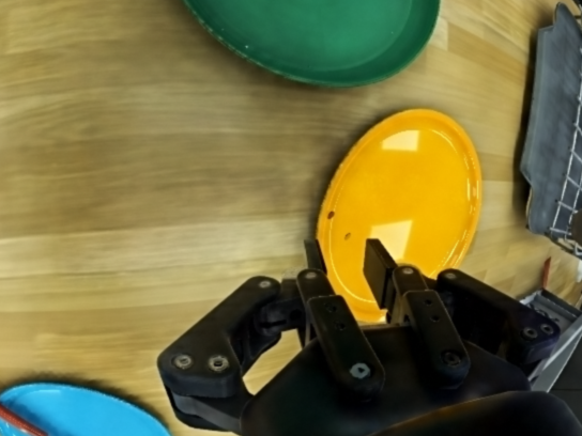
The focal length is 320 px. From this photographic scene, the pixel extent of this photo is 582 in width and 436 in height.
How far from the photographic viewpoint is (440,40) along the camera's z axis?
0.206 m

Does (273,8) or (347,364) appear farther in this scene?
(273,8)

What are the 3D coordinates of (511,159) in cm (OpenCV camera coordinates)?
(24.2, -6.4, 28.6)

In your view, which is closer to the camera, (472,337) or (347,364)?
(347,364)

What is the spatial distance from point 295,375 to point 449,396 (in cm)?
4.1

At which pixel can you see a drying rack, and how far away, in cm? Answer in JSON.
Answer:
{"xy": [550, 162], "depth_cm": 28.9}

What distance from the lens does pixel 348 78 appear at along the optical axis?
177mm

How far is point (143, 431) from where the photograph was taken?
215 millimetres

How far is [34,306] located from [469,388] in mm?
232

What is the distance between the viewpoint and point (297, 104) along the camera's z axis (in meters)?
0.182

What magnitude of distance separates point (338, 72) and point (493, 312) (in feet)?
0.511

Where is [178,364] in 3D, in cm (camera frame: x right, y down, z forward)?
(-3.0, 3.9, 7.5)

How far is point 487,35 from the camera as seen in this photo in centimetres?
22.4

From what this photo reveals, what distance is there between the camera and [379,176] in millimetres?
218

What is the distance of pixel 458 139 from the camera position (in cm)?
23.3

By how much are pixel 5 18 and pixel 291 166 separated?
0.198 m

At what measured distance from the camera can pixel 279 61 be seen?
0.547 ft

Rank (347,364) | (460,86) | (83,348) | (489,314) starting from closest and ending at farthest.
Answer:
(347,364), (489,314), (83,348), (460,86)
